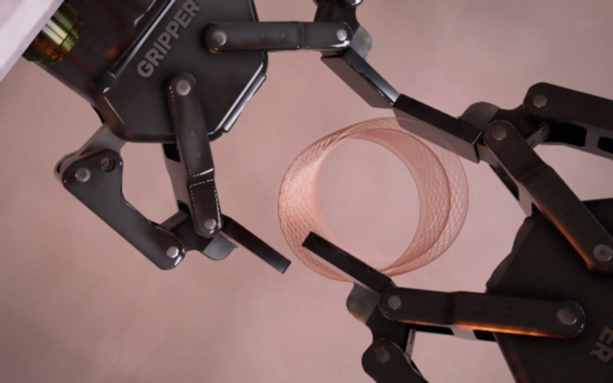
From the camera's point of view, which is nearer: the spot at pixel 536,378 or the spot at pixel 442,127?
Looking at the spot at pixel 536,378 and the spot at pixel 442,127, what sits nearer the lens is the spot at pixel 536,378.
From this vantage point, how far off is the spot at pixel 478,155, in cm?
Seen from the camera, the spot at pixel 478,155 lies at a depth of 27.7 cm.
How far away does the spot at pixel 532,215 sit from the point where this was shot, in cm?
In camera coordinates, the spot at pixel 532,215 has a depth of 25.1 cm.
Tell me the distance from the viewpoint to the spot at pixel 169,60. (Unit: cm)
The depth at the spot at pixel 169,60 is 27.6 cm.
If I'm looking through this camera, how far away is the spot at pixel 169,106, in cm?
The z-distance from the camera to the spot at pixel 169,106 is 27.6 cm.
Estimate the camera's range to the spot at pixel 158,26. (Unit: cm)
The depth at the spot at pixel 158,26 is 27.2 cm.
